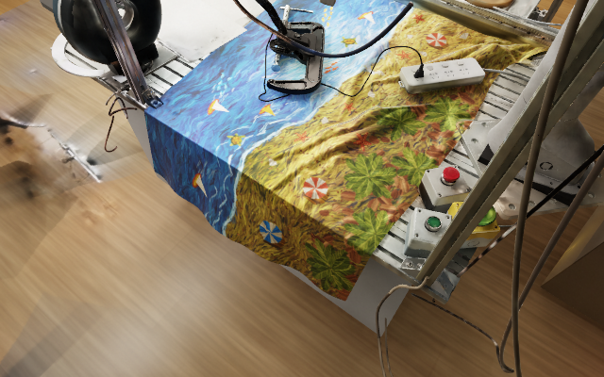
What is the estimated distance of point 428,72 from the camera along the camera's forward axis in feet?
3.348

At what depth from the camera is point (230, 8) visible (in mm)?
1225

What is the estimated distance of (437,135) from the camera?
0.939 m

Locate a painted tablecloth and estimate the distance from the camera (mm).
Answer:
(252, 173), 868 mm

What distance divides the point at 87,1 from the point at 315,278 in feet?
2.611

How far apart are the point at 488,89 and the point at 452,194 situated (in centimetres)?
43.0

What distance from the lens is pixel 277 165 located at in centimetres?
88.2

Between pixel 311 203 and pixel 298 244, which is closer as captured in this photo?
pixel 311 203

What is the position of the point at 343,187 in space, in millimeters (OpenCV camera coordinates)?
(91, -3, 851)

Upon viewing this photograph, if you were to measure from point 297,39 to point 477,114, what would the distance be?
499mm

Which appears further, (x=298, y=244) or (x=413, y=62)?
(x=413, y=62)

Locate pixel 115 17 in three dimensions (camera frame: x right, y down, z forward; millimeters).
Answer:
(-386, -354, 815)

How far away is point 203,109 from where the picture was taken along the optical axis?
3.207 ft

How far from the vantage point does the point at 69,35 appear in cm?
89.6

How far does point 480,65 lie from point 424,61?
149mm

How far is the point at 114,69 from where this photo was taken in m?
1.006

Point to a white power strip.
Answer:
[437,71]

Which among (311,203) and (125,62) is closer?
(311,203)

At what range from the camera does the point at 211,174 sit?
3.054ft
